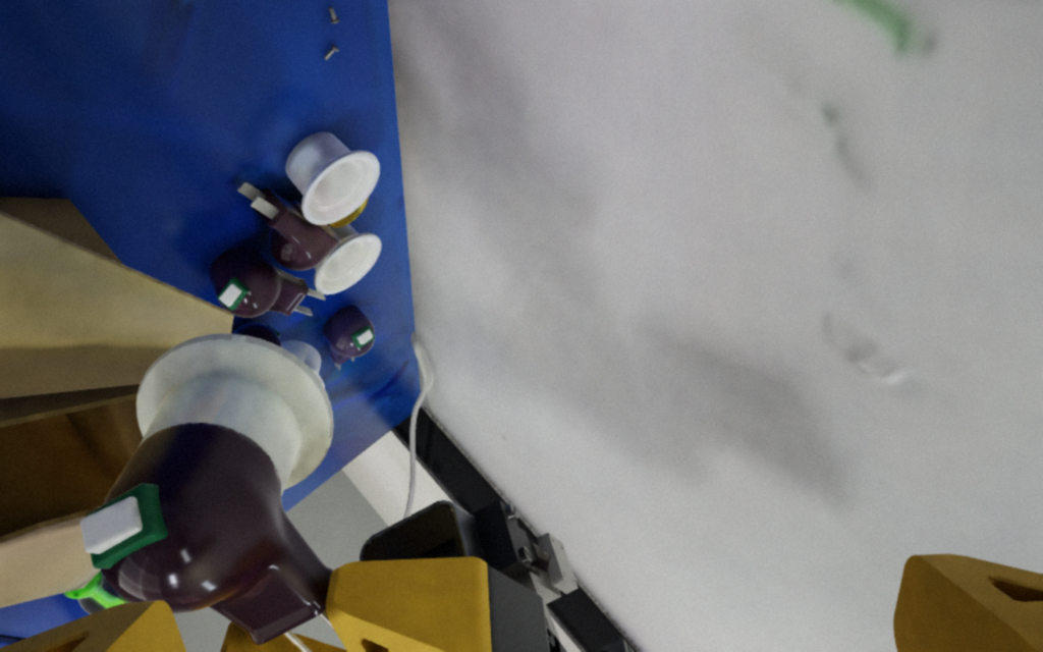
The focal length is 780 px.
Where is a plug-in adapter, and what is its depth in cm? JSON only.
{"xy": [232, 550], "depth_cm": 15.3}
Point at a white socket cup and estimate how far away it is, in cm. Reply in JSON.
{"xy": [346, 171], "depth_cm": 42.5}
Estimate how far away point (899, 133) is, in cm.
20.7
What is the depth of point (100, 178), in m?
0.329
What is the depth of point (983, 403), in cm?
24.1
